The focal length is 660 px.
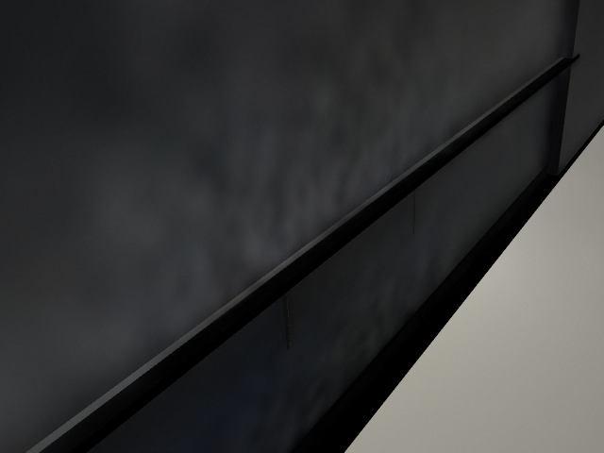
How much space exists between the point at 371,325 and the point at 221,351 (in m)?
1.25

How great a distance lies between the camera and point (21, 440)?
1.71m

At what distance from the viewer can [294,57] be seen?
2.37 m

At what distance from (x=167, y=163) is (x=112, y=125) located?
0.24 meters

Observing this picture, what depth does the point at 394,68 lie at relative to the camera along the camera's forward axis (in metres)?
3.05

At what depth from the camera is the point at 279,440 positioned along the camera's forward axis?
2864 millimetres

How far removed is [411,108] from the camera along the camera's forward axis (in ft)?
10.82

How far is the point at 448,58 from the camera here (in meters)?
3.56

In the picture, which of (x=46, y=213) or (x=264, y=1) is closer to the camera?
(x=46, y=213)

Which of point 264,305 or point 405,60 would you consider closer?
point 264,305

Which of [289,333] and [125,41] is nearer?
[125,41]

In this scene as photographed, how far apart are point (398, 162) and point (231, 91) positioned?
1386mm

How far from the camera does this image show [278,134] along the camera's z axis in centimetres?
238.4

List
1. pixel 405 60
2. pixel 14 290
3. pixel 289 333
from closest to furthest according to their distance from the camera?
1. pixel 14 290
2. pixel 289 333
3. pixel 405 60

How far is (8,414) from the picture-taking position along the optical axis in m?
1.65

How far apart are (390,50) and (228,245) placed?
1.29 m

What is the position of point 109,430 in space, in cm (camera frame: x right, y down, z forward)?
(-53.5, 56.7, 182.4)

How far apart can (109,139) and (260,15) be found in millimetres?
724

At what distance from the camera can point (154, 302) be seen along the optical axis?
2.02 m

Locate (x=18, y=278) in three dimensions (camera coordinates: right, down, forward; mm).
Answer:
(-689, 127, 1598)

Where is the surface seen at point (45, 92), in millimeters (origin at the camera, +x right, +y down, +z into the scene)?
(-606, -316, 1556)

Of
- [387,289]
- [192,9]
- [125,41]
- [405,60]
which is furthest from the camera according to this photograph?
[387,289]

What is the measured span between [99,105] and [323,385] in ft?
6.15
